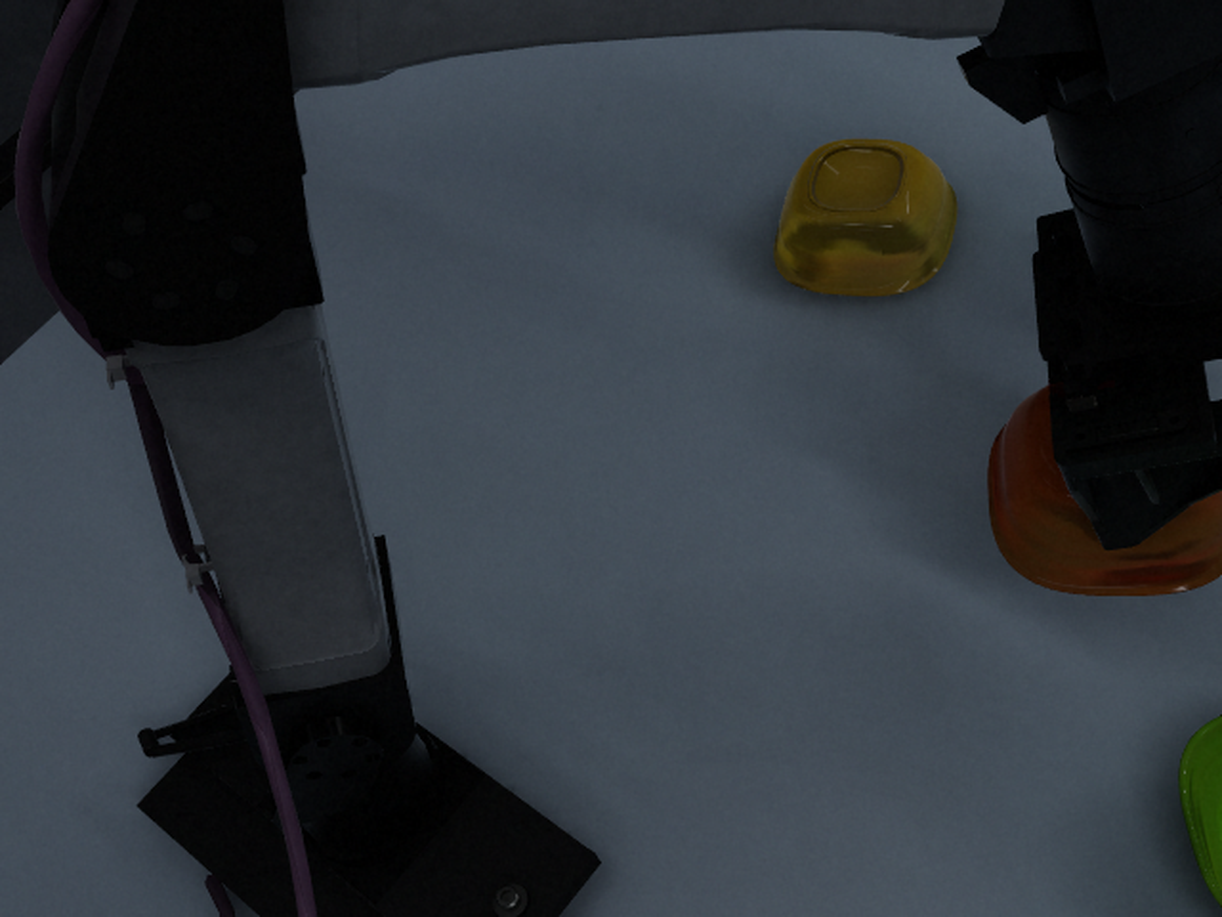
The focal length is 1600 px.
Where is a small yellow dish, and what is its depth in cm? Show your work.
Position in the image: (858, 214)
Endpoints: (781, 217), (956, 217)
Size in pixels = 956 - 781 = 175 px
Actual size ≈ 9.5 cm
Distance = focal length · actual size / size in pixels = 1600 · 9.5 / 175 = 86.9 cm
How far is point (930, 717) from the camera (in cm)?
70.2
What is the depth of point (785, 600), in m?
0.753
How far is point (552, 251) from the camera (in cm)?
92.3
